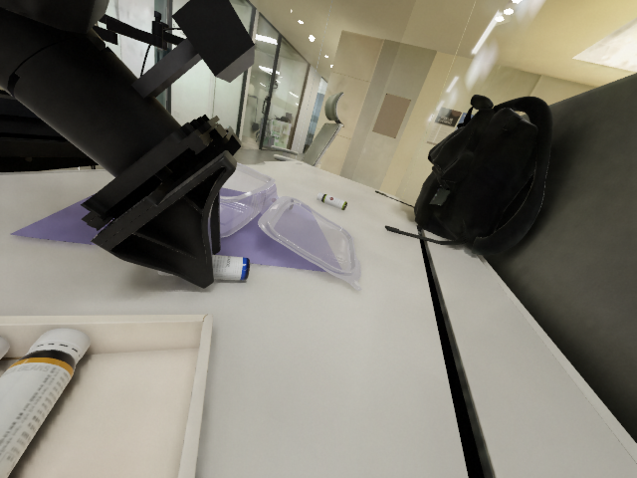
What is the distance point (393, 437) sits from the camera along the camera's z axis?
147 mm

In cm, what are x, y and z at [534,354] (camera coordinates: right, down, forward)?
(26.2, 13.9, 27.2)

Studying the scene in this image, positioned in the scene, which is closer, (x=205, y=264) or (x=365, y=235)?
(x=205, y=264)

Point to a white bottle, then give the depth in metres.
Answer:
[230,267], 0.221 metres

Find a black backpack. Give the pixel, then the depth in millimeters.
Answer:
[466, 204], 556 millimeters

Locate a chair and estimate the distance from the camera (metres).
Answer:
(324, 132), 1.802 metres

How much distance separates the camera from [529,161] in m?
0.489

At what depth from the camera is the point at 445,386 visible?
0.635 ft

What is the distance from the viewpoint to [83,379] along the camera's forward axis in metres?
0.126

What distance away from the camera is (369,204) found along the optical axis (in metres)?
0.737

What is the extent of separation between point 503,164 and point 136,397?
2.198 ft

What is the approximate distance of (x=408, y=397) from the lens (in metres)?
0.175

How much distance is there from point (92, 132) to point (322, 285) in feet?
0.749

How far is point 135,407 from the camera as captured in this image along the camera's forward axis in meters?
0.122

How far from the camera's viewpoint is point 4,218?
0.218m

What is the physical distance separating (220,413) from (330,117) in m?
1.836

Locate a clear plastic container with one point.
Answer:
[302,219]

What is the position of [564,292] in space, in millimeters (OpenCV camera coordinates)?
(376, 81, 343)

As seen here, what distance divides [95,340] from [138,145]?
0.391 feet

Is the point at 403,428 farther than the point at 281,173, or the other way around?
the point at 281,173

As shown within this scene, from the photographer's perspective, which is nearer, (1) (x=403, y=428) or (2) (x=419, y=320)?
(1) (x=403, y=428)
